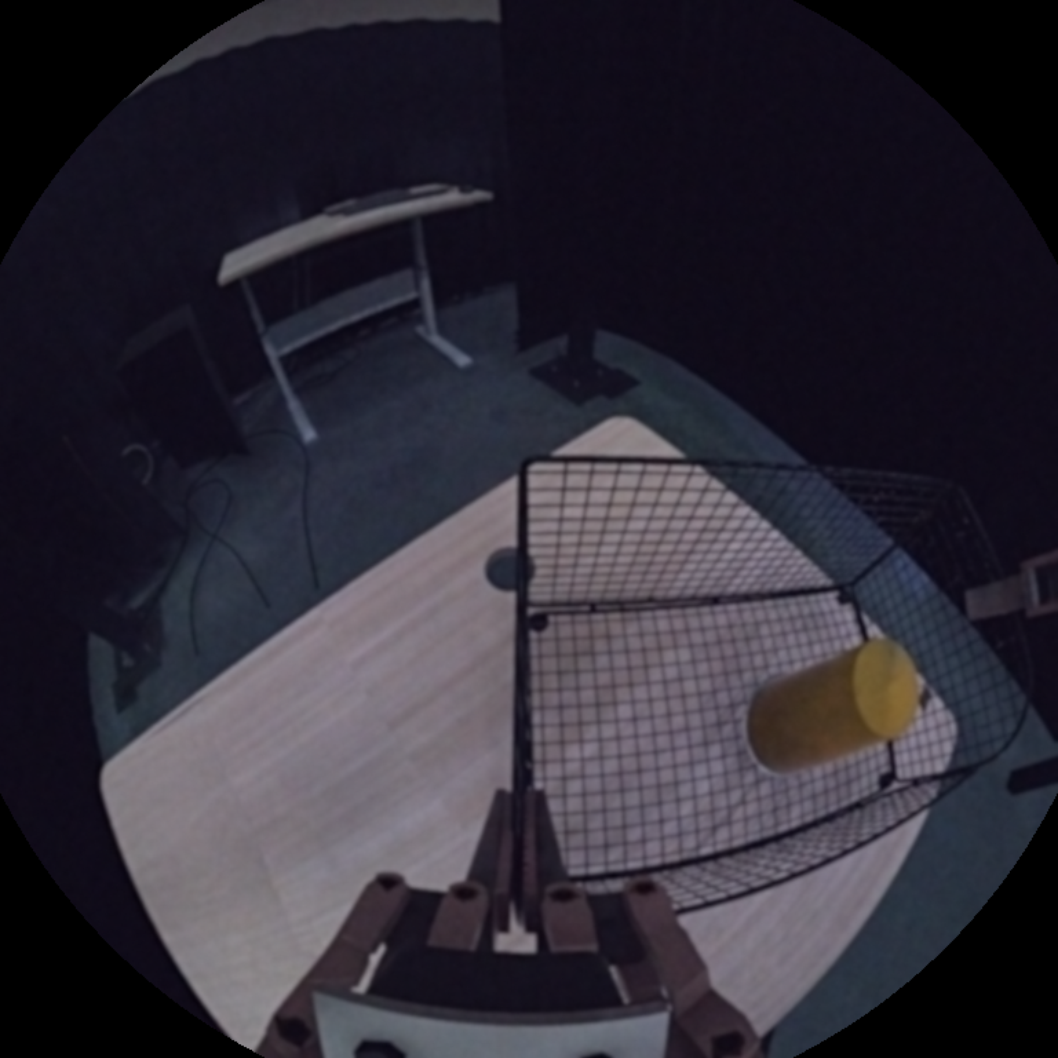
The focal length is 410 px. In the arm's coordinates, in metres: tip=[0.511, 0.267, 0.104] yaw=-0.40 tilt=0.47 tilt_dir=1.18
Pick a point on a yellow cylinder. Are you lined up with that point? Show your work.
Yellow cylinder: at (792, 743)
Where the gripper would land: (525, 792)
Gap right in the picture ≈ 0.169 m
Gap up in the picture ≈ 0.014 m
Picture right, in the arm's axes = (cos(yaw), sin(yaw)) = (cos(-0.40), sin(-0.40)) = (0.921, -0.389)
Picture up, in the arm's axes = (-sin(yaw), cos(yaw)) = (0.389, 0.921)
Move = gap right × picture right + gap up × picture up = 0.169 × (0.921, -0.389) + 0.014 × (0.389, 0.921) = (0.161, -0.053) m
Target = tip + move = (0.511, 0.267) + (0.161, -0.053) = (0.672, 0.214) m
Length of the move = √(0.161² + (-0.053)²) = 0.169 m
Lined up (within 0.02 m)? 0.169 ≥ 0.02, so no
